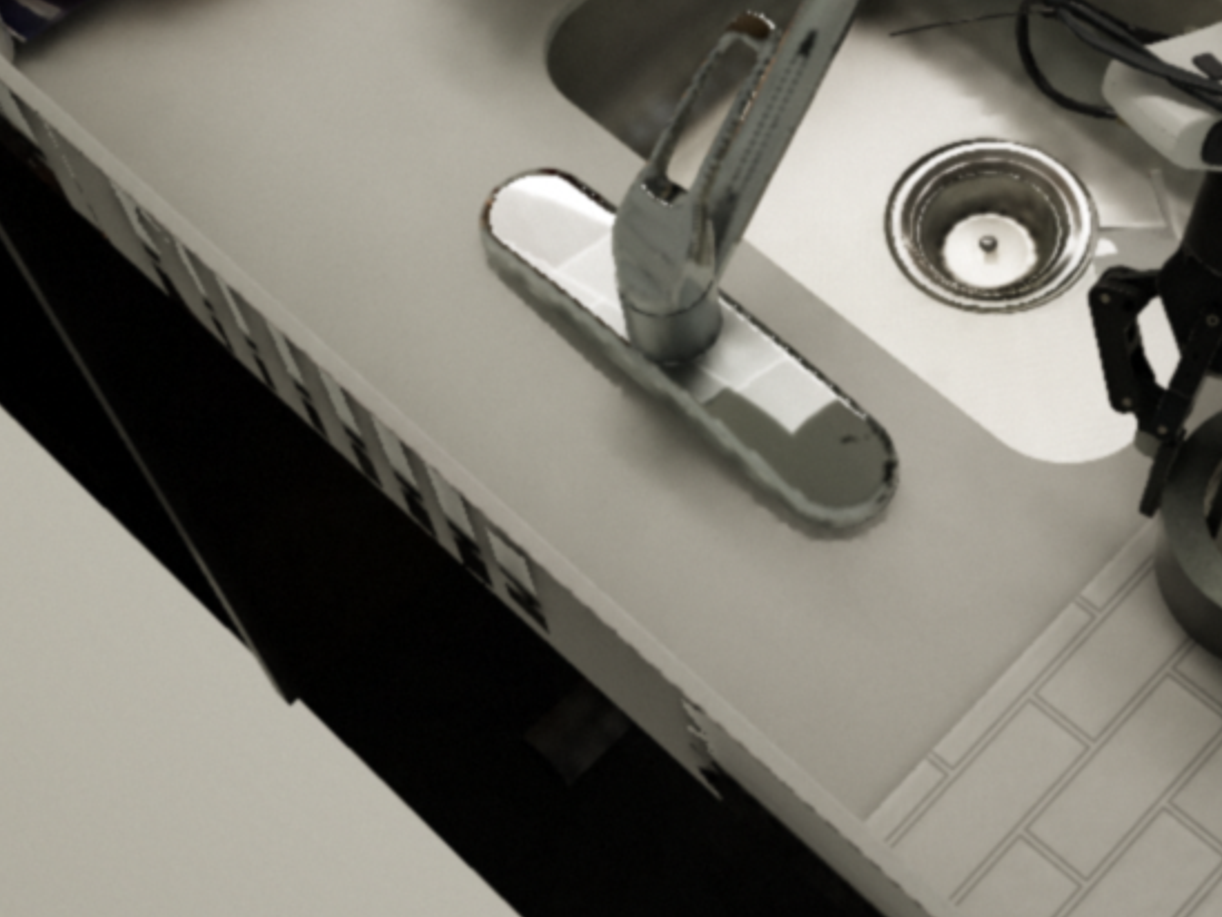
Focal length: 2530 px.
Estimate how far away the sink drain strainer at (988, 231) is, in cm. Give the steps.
Real span ≈ 8.1 cm
Edges: (915, 231), (1061, 231)
Span in pixels = 1061 − 915 = 146 px
Depth = focal length × real span / span in pixels = 2530 × 8.1 / 146 = 140.4 cm
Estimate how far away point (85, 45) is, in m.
1.332
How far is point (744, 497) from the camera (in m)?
1.170
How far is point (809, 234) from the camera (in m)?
1.413
